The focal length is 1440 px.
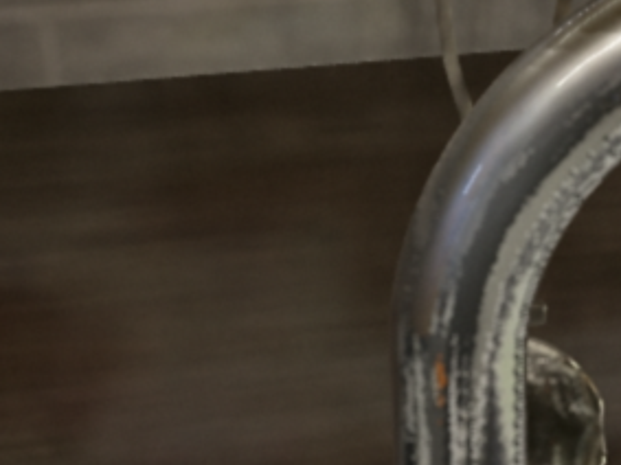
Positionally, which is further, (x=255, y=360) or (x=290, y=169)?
(x=255, y=360)

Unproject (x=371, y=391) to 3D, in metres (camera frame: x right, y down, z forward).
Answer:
(0.014, 0.036, 0.330)

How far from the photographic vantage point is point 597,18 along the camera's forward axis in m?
0.15

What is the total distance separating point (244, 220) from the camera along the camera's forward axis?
12.04 inches

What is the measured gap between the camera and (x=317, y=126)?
0.30 m

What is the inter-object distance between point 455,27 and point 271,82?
0.04 metres

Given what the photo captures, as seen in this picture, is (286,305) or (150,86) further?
(286,305)

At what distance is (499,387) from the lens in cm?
15.9

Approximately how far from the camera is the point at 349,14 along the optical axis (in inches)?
10.25

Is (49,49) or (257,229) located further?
(257,229)

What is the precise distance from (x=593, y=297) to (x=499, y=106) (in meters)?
0.18

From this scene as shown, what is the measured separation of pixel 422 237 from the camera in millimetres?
155

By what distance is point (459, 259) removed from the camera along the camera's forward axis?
0.15m

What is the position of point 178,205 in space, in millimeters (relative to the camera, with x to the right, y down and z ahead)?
(-27, -6, 302)

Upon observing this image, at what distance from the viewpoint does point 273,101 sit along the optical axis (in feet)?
0.96

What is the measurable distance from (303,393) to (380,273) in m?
0.04
